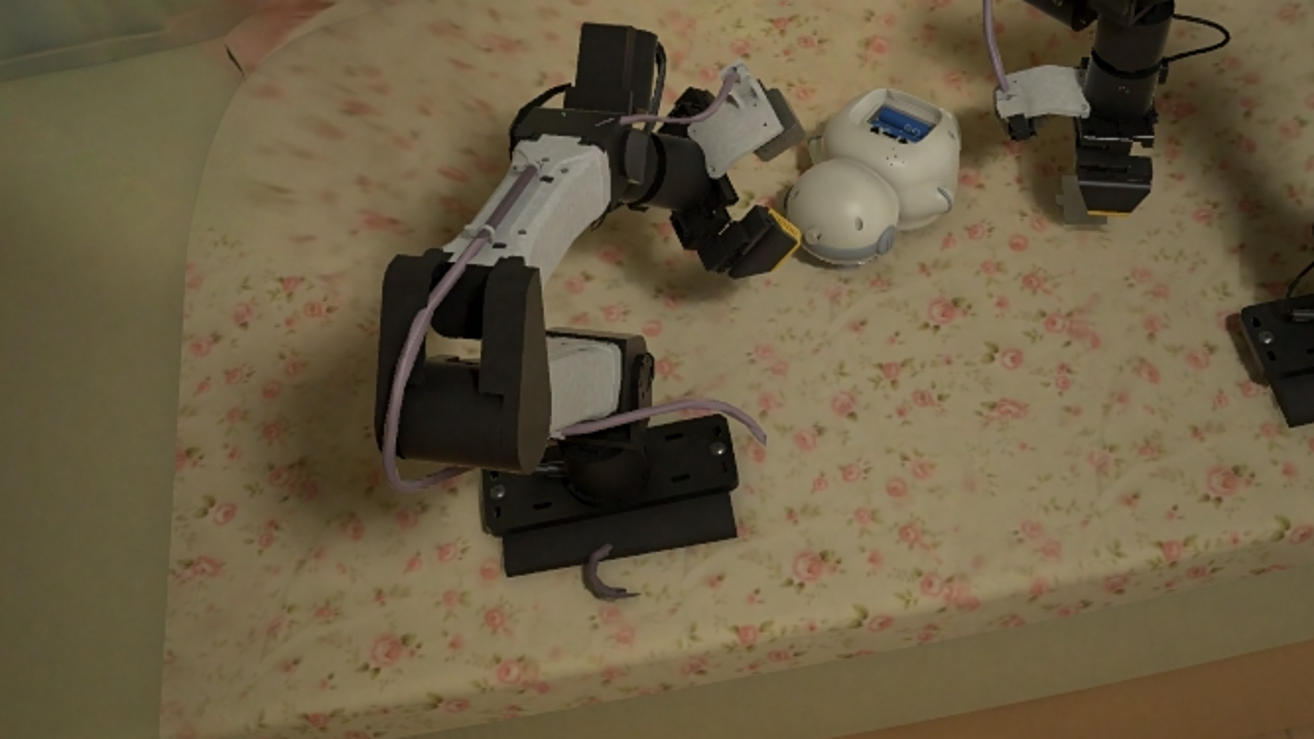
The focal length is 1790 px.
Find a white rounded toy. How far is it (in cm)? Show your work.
Position in the image: (907, 192)
Edges: (835, 116), (910, 230)
Size in pixels = sqrt((910 - 835)**2 + (230 - 116)**2) = 136 px
Physical size ~ 11.9 cm
Distance = focal length * physical size / size in pixels = 1790 * 11.9 / 136 = 156.6 cm
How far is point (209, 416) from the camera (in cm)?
149.7
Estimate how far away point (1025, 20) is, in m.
1.733
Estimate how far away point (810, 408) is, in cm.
146.9
